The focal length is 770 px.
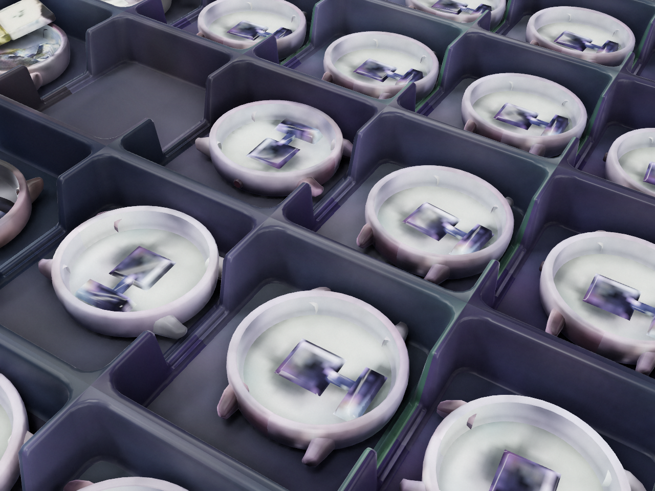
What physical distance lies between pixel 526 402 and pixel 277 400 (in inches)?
2.34

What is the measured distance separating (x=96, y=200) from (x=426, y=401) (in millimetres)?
119

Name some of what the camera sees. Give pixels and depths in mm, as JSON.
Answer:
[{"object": "white watch case", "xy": [278, 164], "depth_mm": 254}]

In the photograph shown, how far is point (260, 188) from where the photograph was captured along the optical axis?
24.5 cm

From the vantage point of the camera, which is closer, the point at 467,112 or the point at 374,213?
the point at 374,213

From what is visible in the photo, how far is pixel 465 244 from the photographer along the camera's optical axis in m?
0.227

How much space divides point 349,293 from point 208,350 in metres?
0.041

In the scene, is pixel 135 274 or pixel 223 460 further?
pixel 135 274

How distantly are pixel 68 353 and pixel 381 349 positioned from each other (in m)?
0.081

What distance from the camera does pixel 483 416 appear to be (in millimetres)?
184

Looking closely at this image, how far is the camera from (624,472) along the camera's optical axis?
0.169 m

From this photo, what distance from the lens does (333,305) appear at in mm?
206

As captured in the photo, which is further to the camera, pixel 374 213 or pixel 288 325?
pixel 374 213

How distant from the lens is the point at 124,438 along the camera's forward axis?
16.8 cm

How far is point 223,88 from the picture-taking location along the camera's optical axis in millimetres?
275

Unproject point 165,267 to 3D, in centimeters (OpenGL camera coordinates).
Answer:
(-4.6, -0.6, -21.6)

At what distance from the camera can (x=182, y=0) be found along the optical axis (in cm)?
35.0

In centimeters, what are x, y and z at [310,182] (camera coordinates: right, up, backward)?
(-0.5, 2.0, -24.4)
